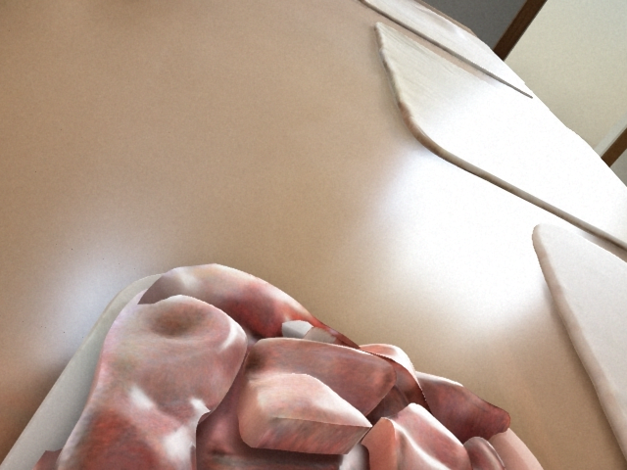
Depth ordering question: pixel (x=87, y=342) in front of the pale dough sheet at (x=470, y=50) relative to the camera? Yes
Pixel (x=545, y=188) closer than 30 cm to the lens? No
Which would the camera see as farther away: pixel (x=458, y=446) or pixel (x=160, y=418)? Pixel (x=458, y=446)
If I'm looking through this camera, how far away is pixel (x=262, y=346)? 15.4 cm
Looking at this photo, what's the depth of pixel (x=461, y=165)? 43.6 cm
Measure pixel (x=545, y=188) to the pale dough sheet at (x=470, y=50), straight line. 60.8 cm
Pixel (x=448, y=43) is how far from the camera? 94.0 cm
